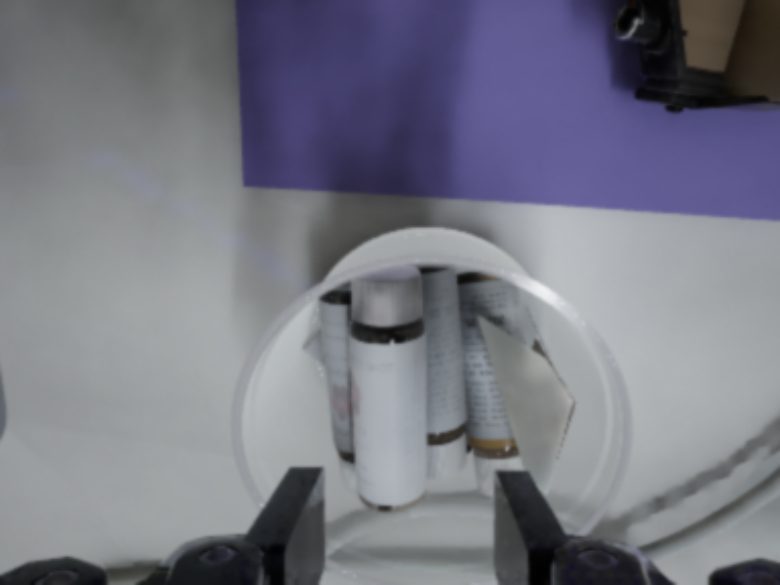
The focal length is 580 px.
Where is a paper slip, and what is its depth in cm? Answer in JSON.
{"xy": [539, 386], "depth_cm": 18.8}
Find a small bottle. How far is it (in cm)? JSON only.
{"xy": [393, 423], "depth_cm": 17.4}
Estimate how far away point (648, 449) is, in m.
0.257
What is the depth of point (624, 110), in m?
0.205
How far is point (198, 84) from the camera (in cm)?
20.5
